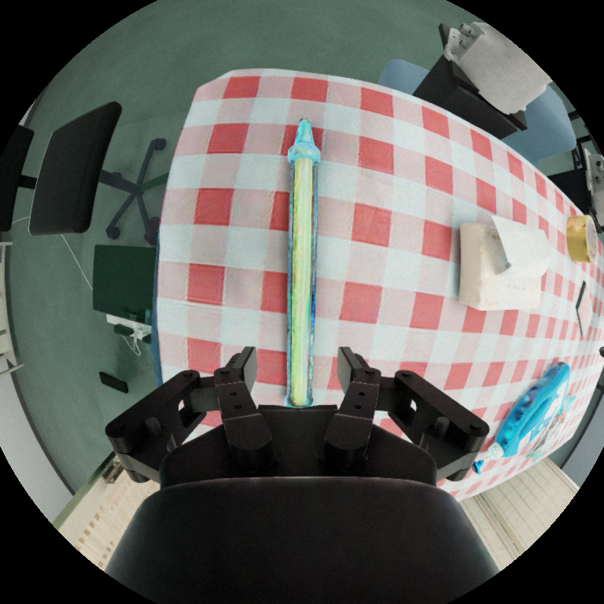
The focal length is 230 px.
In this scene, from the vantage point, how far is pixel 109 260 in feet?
2.332

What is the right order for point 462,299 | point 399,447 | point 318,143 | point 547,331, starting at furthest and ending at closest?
point 547,331 > point 462,299 > point 318,143 > point 399,447

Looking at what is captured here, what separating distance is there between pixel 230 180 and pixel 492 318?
36.3 cm

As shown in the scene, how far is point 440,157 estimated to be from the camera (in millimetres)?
202

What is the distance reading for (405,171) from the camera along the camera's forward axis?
0.676ft

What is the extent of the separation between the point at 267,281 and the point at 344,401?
0.165 m

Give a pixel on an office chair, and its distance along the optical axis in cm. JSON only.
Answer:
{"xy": [86, 154], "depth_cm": 37.1}

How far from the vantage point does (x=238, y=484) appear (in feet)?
0.075

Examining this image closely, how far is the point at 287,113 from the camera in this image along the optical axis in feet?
0.632

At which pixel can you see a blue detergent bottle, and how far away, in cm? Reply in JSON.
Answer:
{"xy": [517, 432], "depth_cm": 22.9}

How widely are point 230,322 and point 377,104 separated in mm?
302

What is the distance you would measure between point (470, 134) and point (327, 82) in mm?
202

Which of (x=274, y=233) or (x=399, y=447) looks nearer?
(x=399, y=447)

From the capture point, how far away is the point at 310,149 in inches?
6.87

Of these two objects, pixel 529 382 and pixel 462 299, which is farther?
pixel 529 382

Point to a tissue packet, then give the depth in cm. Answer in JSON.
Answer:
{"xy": [526, 293], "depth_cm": 18.8}

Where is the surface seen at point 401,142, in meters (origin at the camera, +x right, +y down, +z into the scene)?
(0.112, -0.179, 0.200)

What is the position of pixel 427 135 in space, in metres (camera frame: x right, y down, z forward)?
(0.150, -0.199, 0.197)

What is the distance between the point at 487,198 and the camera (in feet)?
0.688

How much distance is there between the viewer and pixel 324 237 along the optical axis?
0.713ft
